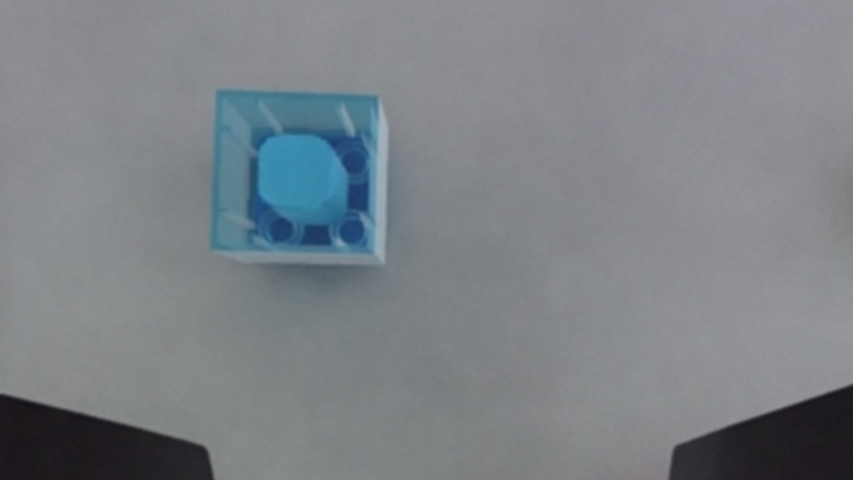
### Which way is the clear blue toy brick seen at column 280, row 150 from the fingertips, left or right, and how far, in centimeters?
3.4 to the left

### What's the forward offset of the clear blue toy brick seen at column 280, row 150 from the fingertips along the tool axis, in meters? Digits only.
0.055

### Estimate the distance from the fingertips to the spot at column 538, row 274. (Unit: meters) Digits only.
0.073

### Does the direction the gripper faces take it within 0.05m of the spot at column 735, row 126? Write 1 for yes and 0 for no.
0

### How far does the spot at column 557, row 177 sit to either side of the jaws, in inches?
0.9 to the right

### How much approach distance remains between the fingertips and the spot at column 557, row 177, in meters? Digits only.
0.081

